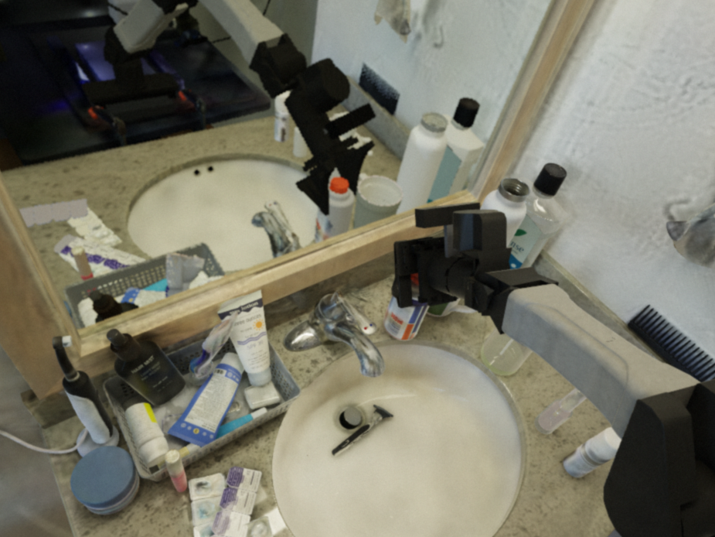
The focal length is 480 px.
**Could you figure out which of the black bottle @ column 150, row 377 and the black comb @ column 635, row 327 is farther away?**
the black comb

**The spot at pixel column 444, row 281 nearer to the lens than the spot at pixel column 482, row 473?**
yes

**What depth does the camera see the spot at pixel column 62, row 104 at? Measure in cm.**
roughly 40.3 cm

**need distance the white tube @ column 249, row 320 to the spot at pixel column 301, row 319
Measure in cm.**
roughly 15.3 cm

**Estimate how far from the lens the spot at pixel column 74, row 276 is. Measure in cm.**
roughly 53.0 cm

**Does the spot at pixel column 242, row 197 appear deeper in the image than the white tube @ column 249, row 320?**
no

